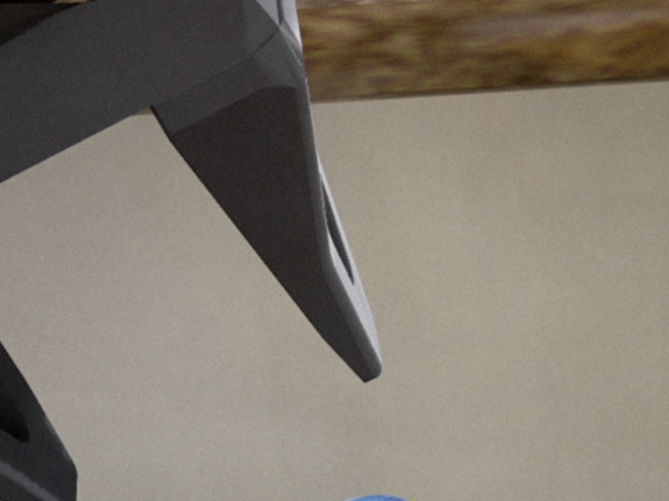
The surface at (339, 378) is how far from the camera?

roughly 801 millimetres

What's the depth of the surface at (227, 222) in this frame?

roughly 766 millimetres

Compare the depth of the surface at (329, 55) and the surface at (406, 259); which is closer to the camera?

the surface at (329, 55)

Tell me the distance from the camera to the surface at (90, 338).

roughly 804 millimetres

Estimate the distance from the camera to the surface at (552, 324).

roughly 775 millimetres

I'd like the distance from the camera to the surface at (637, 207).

roughly 742 millimetres

